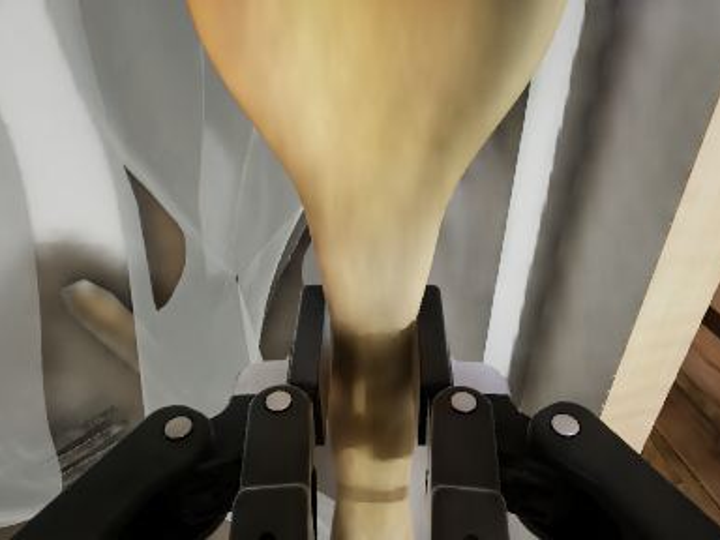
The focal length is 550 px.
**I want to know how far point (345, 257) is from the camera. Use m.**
Point (345, 257) sits about 0.121m away.

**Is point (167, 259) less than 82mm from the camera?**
No.

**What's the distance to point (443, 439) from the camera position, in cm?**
9.9cm, roughly.

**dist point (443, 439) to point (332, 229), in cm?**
It's about 4.8cm.

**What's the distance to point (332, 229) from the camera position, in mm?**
118mm or so.

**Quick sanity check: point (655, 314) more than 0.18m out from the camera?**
No.

